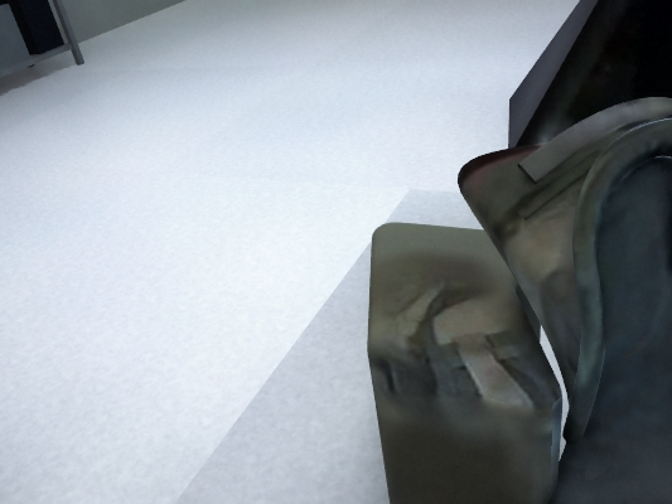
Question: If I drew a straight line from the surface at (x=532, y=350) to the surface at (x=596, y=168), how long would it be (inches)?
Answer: 7.5

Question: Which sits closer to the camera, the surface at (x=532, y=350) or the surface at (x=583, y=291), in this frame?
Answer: surface at (x=583, y=291)

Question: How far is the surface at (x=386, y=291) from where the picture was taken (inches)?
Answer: 24.7

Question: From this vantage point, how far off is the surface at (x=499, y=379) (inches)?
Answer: 19.7

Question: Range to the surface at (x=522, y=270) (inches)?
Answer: 18.2

